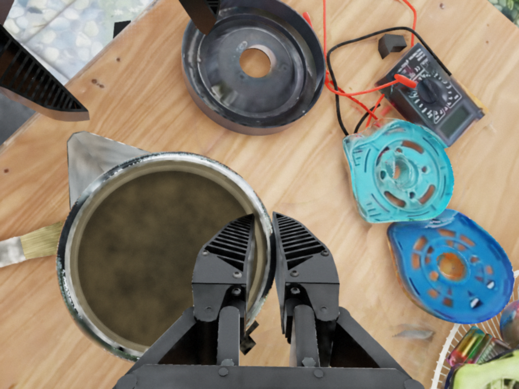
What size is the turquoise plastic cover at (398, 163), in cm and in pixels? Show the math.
True size ≈ 11.8 cm
Endpoints: (388, 117), (411, 221)
Size in the image = √((411 − 388)² + (221 − 117)²) = 107 px
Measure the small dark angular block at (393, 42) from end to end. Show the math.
True size ≈ 3.4 cm
Endpoints: (378, 49), (403, 38)
Size in the image = √((403 − 378)² + (49 − 38)²) = 27 px
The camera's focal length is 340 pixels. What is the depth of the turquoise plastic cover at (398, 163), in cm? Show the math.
Depth = focal length × true size ÷ size in the image = 340 × 11.8 ÷ 107 = 37.5 cm
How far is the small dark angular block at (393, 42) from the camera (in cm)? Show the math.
Depth = focal length × true size ÷ size in the image = 340 × 3.4 ÷ 27 = 42.8 cm
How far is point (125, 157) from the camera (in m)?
0.201
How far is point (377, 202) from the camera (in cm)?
37.6
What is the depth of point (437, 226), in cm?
39.4
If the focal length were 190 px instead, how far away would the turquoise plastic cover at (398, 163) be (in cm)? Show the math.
Depth = focal length × true size ÷ size in the image = 190 × 11.8 ÷ 107 = 21.0 cm
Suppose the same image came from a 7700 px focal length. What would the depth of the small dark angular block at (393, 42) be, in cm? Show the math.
Depth = focal length × true size ÷ size in the image = 7700 × 3.4 ÷ 27 = 969.6 cm
